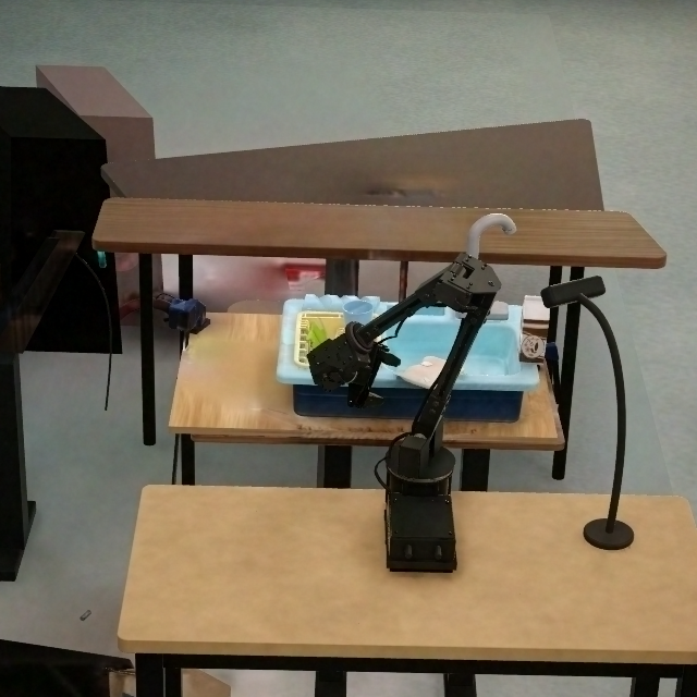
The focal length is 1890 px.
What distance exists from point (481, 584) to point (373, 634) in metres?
0.191

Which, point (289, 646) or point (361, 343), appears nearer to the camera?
point (289, 646)

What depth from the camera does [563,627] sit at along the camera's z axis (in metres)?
2.487

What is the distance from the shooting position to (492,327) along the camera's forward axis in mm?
3024

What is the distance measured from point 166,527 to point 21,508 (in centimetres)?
112.0

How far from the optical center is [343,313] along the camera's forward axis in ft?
9.722

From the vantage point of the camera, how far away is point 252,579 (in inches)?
100.95

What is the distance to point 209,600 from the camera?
251.9cm

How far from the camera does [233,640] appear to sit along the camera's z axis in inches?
96.11

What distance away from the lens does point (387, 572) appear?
101.95 inches

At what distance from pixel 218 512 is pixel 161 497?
9.2 cm

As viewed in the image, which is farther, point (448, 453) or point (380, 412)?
point (380, 412)

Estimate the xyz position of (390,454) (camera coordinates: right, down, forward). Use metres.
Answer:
(0.059, 0.149, 2.654)

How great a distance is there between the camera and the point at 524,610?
2520 mm

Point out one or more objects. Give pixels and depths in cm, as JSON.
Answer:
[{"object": "gray toy faucet spout", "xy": [476, 230], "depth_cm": 298.6}, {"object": "blue clamp", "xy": [183, 314], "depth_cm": 305.4}]

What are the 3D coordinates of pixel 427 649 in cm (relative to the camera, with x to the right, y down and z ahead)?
(10.2, 38.9, 244.7)

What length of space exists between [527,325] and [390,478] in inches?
14.08

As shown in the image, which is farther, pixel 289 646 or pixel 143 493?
pixel 143 493
